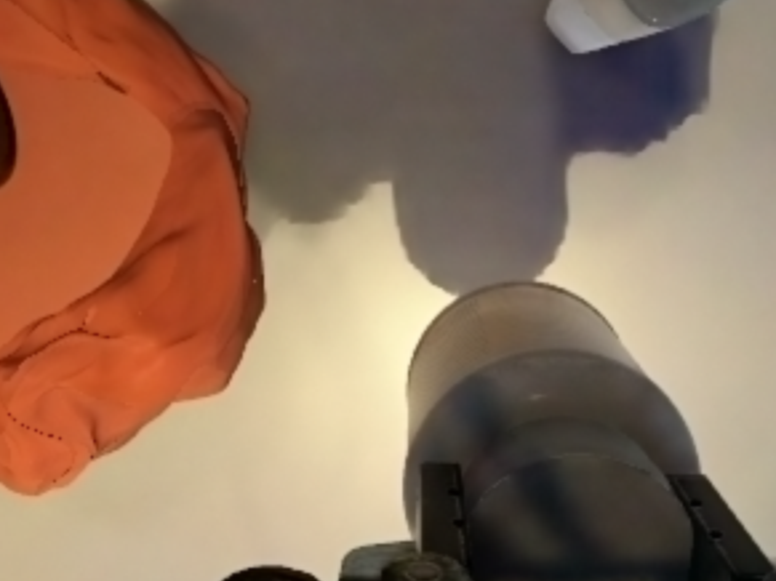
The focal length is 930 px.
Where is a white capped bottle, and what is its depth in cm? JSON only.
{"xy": [508, 337], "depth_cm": 18.6}
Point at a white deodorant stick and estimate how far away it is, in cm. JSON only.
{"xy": [588, 33], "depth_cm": 26.9}
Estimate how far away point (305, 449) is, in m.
0.358
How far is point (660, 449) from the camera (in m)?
0.167
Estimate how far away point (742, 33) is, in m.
0.319
